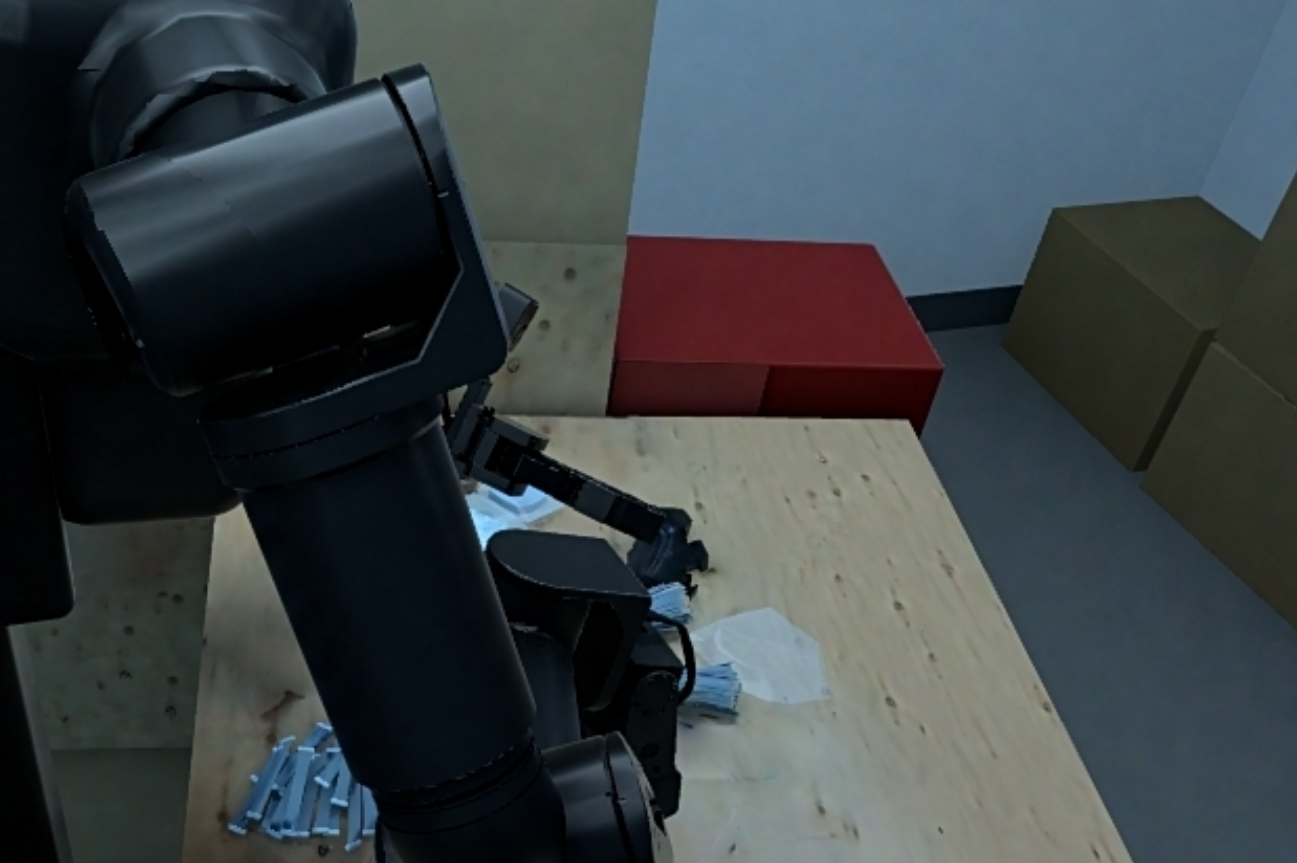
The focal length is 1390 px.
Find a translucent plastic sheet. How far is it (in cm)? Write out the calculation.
Location: (795, 667)
Edges: (718, 620), (824, 699)
Size in the image = √((824 - 718)² + (699 - 620)²) = 132 px
True size ≈ 12.4 cm
Depth = focal length × true size / size in the image = 1390 × 12.4 / 132 = 130.6 cm
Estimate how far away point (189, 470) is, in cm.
74.5
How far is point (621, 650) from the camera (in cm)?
89.1
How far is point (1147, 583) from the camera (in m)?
2.658
